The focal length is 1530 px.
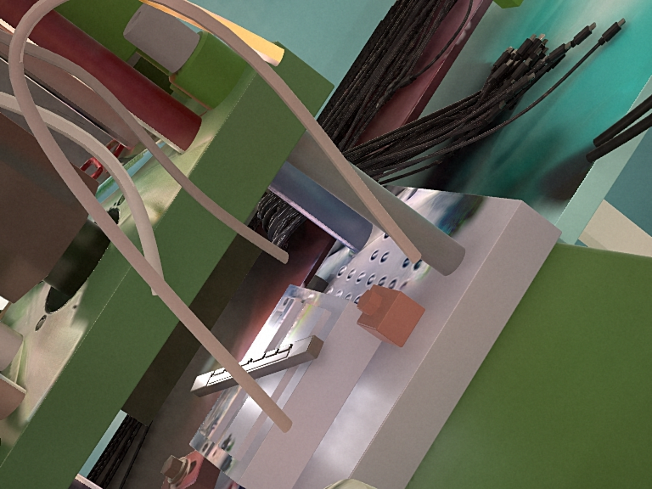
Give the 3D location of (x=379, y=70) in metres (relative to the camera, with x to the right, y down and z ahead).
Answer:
(0.061, -0.196, 1.716)

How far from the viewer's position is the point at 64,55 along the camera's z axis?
1.21m

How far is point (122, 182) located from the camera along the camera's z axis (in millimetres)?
1142

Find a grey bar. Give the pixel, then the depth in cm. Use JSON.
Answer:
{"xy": [268, 362], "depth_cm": 135.8}

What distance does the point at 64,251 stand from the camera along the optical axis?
1294 millimetres

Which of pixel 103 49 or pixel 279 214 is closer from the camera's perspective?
pixel 103 49

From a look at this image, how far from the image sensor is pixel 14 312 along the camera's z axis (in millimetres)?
1409

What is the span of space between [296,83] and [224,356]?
320mm

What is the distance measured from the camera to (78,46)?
1.21m

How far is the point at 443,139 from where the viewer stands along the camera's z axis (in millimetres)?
1512

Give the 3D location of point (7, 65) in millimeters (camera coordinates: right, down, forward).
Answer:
(-362, -203, 1734)

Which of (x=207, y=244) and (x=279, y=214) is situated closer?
(x=207, y=244)

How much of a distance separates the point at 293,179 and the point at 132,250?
53.3cm

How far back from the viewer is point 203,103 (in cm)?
125.7

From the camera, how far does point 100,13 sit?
127.2cm

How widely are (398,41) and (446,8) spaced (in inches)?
3.62

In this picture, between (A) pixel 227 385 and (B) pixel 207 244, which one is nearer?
(B) pixel 207 244

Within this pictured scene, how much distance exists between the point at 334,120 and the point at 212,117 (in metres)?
0.49
